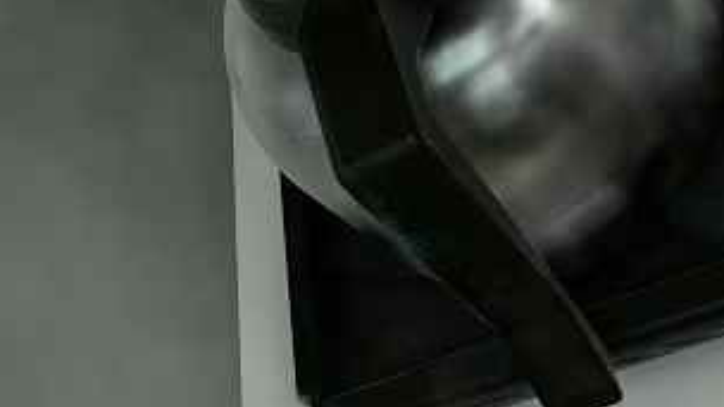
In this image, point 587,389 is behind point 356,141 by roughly 0.055 m.
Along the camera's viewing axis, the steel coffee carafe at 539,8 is 0.280 m out.
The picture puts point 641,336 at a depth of 0.335 m.
